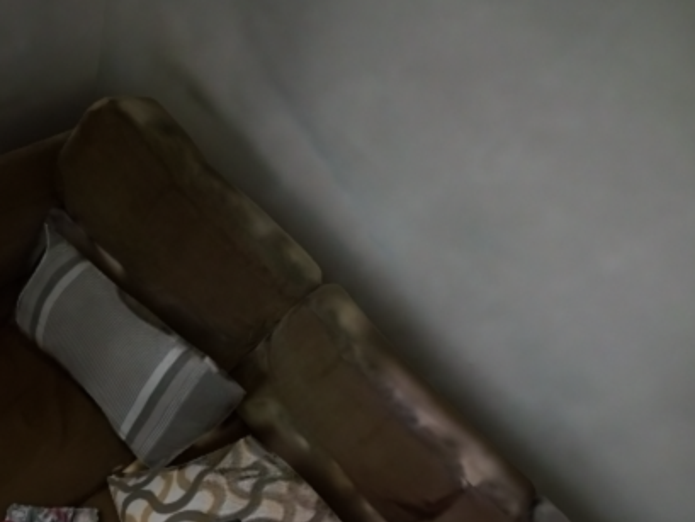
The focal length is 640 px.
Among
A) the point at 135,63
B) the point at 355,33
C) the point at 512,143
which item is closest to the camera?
the point at 512,143

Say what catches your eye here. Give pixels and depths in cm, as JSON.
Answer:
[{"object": "striped pillow", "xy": [114, 346], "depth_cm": 141.8}]

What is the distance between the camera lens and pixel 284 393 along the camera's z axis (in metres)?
1.491

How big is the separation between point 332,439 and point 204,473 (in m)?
0.306

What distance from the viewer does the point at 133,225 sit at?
1.507m

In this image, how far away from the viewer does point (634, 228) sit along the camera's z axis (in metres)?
1.316

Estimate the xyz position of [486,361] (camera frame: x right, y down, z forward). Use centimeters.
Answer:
(35.1, 26.3, 167.6)

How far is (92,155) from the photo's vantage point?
149.7 centimetres

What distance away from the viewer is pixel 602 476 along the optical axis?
5.347ft

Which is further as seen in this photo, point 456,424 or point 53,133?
point 53,133

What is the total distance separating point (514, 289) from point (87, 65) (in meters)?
1.460

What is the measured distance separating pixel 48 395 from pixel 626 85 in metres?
1.382

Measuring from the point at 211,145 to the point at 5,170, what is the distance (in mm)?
607

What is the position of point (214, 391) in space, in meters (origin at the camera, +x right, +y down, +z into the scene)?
(-0.299, 0.294, 1.384)

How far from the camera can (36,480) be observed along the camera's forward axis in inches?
52.27

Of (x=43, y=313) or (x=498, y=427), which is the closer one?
(x=43, y=313)

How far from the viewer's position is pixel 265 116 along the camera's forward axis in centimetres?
173.3

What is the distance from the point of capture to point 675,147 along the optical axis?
1.216 meters
